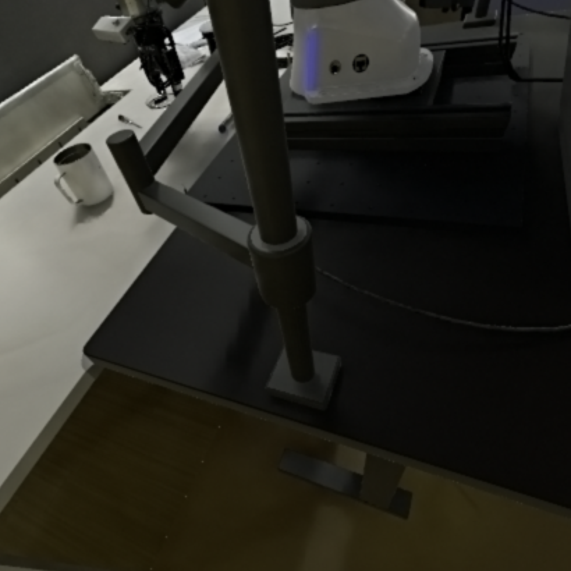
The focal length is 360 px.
The distance from the camera to the white mug near (78, 162) is 726 mm.
The camera sees point (244, 237) at a depth of 249 mm.
The segment joining the white mug near (78, 162) and point (41, 549) has a length of 1098 mm.
Measured from the camera, point (245, 393) is 341 mm away.
Point (522, 204) is at a depth of 485 mm.
The camera is separated from point (543, 380) by 321 mm.
